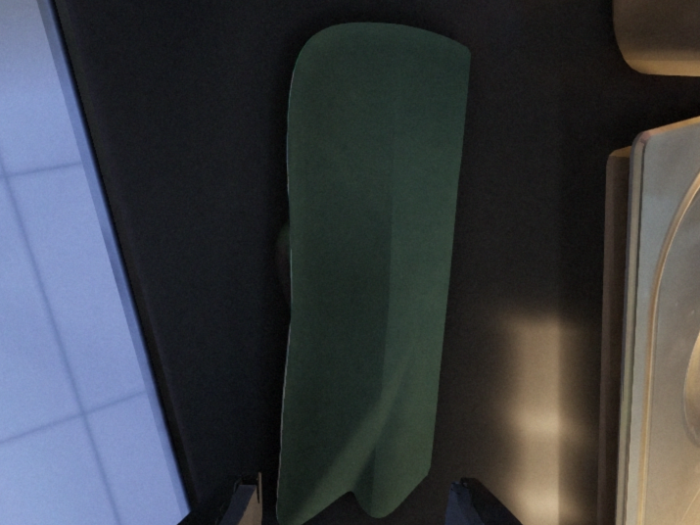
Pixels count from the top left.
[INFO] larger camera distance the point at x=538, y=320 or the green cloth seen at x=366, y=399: The point at x=538, y=320.
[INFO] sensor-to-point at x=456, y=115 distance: 22.4 centimetres.
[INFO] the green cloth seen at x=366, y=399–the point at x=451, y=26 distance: 14.6 centimetres.
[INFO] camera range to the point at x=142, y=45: 17.0 centimetres.
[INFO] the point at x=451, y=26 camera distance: 22.3 centimetres.
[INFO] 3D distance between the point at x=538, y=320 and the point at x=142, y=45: 21.5 centimetres.
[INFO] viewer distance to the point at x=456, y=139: 22.7 centimetres.
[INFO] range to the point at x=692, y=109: 31.4 centimetres.
